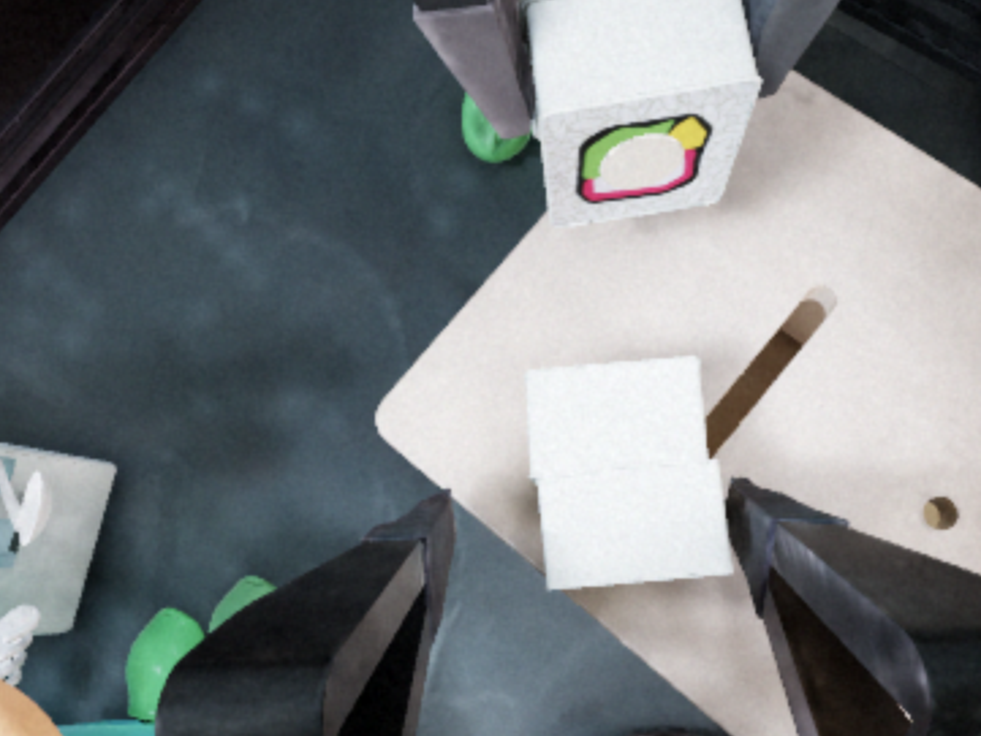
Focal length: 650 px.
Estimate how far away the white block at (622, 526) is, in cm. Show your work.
Physical size: about 3.5 cm
Edge pixels: (543, 534), (725, 516)
Apparent size = sqrt((725 - 543)^2 + (534 - 516)^2) = 183 px
Depth = focal length * physical size / apparent size = 650 * 3.5 / 183 = 12.4 cm
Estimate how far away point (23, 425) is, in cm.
30.4
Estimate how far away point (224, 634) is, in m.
0.09
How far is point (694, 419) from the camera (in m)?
0.13
